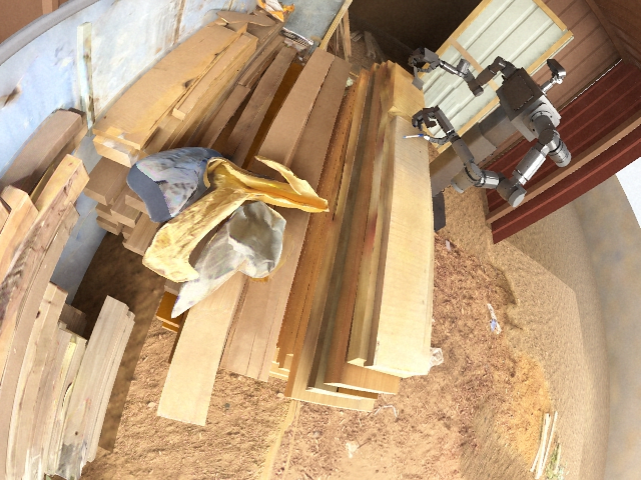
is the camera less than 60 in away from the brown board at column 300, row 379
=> yep
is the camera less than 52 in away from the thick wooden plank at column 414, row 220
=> yep
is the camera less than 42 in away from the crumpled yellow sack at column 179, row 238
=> yep
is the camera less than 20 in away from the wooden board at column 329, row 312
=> nope
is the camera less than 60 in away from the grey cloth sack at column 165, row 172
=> yep
